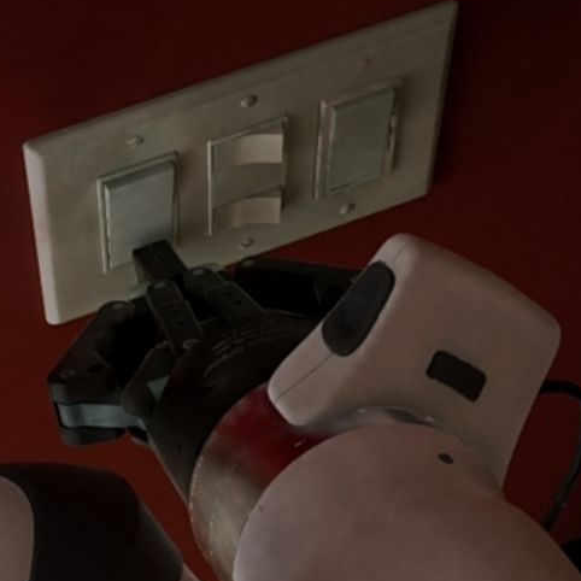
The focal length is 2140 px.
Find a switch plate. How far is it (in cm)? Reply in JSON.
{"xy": [53, 187], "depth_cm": 78.7}
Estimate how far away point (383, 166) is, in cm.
86.1
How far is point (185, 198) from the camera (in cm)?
82.7
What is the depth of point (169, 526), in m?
1.082
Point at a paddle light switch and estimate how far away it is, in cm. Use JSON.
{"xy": [351, 158], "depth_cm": 84.5}
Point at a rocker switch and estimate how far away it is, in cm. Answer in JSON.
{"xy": [224, 216], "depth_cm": 84.7}
